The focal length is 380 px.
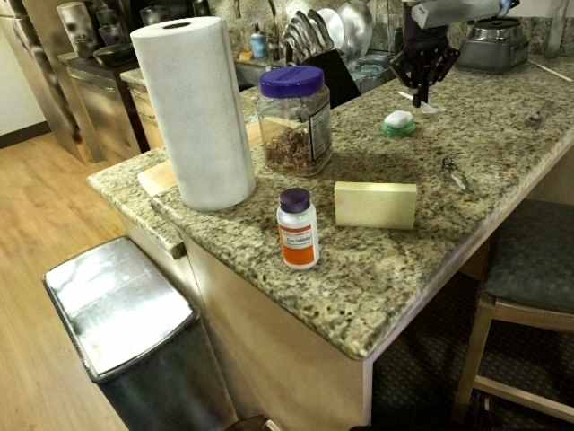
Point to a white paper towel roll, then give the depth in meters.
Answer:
(221, 157), 0.616 meters

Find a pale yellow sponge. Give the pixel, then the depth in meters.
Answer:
(358, 206), 0.560 meters

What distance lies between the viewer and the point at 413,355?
1.474 metres

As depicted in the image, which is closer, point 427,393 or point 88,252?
point 88,252

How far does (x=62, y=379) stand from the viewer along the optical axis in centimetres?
156.3

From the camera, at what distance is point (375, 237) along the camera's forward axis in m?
0.559

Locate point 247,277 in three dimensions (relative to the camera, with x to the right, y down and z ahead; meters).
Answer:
(-0.056, 0.088, 0.543)

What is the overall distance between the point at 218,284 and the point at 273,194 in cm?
21.3

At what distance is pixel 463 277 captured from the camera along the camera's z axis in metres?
1.765

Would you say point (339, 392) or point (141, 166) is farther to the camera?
point (141, 166)

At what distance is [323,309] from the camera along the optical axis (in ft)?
1.512

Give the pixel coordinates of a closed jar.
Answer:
[291, 131]

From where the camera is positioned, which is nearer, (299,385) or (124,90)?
(299,385)

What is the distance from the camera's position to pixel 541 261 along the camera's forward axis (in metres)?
0.929

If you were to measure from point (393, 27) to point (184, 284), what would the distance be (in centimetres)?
120.9

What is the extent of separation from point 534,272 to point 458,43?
84.0 cm

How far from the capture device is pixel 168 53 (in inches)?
20.34

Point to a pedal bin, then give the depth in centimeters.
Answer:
[160,332], 84.7 centimeters

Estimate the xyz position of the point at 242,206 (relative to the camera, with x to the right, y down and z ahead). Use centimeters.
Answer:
(-7.7, -1.6, 66.8)

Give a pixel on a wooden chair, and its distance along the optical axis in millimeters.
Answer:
(534, 252), 954 millimeters

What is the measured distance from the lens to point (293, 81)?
639 mm

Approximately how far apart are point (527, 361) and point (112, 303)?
1.420 meters
